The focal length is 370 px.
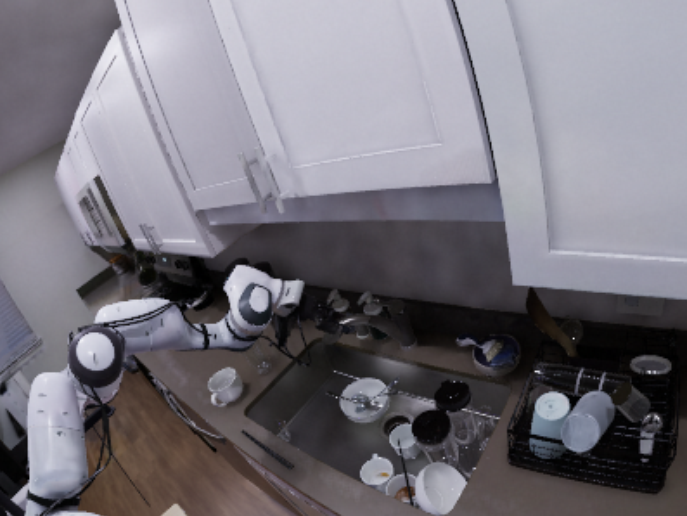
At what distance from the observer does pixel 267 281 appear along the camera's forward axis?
2.974 ft

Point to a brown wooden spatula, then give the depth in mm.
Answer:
[540,316], 681 mm

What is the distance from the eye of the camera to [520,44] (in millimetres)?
314

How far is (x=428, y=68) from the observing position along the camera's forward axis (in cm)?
39.5

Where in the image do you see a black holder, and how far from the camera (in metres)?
[606, 354], 0.655 metres

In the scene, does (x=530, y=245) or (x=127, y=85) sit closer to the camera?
(x=530, y=245)

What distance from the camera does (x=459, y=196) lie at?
0.512 meters

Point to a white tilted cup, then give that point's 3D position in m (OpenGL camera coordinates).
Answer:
[597, 414], at (0.421, -0.262, -0.472)

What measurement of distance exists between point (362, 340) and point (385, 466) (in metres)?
0.428

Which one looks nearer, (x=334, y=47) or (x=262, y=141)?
(x=334, y=47)

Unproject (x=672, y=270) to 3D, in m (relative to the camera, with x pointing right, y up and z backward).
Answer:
(0.388, -0.013, -0.313)

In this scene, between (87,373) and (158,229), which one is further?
(158,229)

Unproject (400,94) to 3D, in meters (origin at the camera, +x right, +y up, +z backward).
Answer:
(0.072, 0.214, -0.445)

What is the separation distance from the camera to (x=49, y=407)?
0.435 metres

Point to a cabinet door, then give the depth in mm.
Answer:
(198, 99), 713 mm

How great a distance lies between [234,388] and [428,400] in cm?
62.4

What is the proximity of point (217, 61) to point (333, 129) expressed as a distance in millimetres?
291

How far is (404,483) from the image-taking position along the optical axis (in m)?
0.841

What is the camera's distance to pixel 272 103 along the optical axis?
0.590 m

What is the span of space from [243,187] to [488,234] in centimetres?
57.7

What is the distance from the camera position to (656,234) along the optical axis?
1.034 feet
